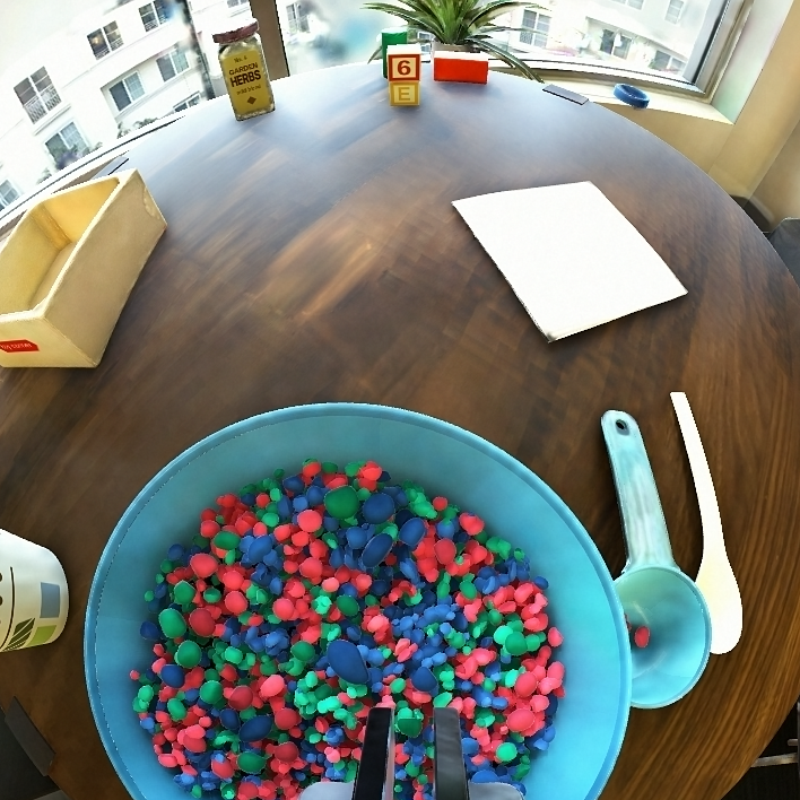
fingertip-to-white napkin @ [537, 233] distance = 0.276 m
the blue measuring spoon @ [674, 654] camera depth = 0.152 m
the cream wooden box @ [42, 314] forward distance from tips along the gripper's pointing direction = 0.074 m
the cream wooden box lateral position vs fingertips = 0.209 m to the left
Image up/down needed from the gripper axis for the cream wooden box = up
claw alignment to the point at [132, 179] = 0.198 m to the left; 0.248 m up
the point at [132, 179] depth (from camera) = 0.205 m
side shift to align with the blue measuring spoon @ [674, 654] = 0.118 m to the right
